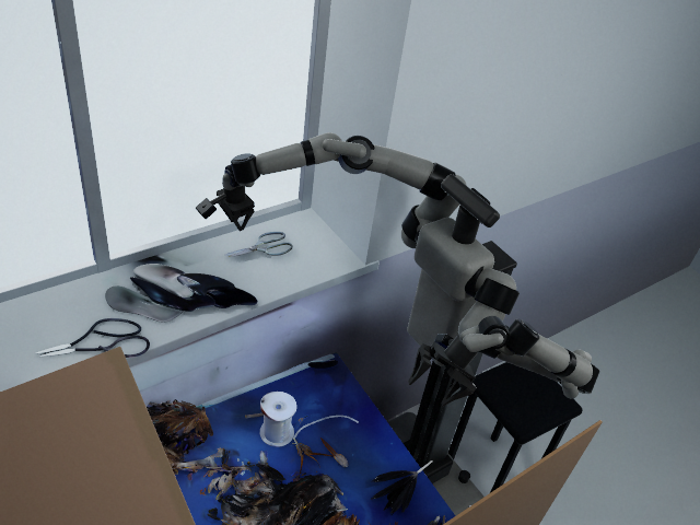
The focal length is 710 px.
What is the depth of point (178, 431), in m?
1.890
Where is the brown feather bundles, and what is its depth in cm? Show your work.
Pixel: (177, 429)
Endpoints: (173, 401), (192, 448)
Apparent size = √((192 - 173)² + (448 - 401)²) = 51 px
True size ≈ 13.7 cm
Depth = focal length × true size / apparent size = 710 × 13.7 / 51 = 190.7 cm
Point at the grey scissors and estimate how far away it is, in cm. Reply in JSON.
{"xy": [233, 254], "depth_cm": 215.1}
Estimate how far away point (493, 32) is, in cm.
188.9
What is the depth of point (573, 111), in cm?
234.6
